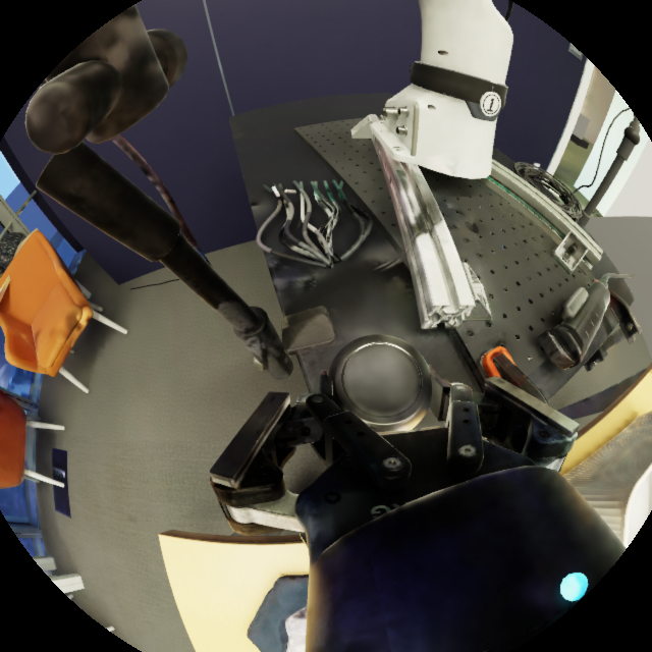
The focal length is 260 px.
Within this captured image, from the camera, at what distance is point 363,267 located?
0.268 m

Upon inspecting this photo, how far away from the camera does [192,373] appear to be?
1.101 meters

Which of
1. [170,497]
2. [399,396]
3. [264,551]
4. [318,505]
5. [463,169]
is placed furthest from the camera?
[170,497]

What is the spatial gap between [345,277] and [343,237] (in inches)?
2.35

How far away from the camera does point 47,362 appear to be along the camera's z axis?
72.5cm

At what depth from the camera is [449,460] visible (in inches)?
2.67

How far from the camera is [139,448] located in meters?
0.924

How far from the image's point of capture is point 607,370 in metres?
0.911

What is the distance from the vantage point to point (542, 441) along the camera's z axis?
6.5 cm

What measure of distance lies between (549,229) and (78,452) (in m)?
2.090

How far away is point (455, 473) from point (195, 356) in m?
1.278

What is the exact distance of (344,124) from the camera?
44.8cm

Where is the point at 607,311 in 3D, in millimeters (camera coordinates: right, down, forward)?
(430, -23, 223)

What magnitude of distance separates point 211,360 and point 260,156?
3.150 ft

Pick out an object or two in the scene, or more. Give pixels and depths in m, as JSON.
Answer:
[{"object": "chair", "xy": [41, 286], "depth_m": 0.844}]

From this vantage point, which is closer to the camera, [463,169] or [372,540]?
[372,540]

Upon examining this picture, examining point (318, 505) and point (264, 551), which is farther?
point (264, 551)

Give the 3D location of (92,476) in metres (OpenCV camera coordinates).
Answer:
(-1.292, 0.830, 0.827)
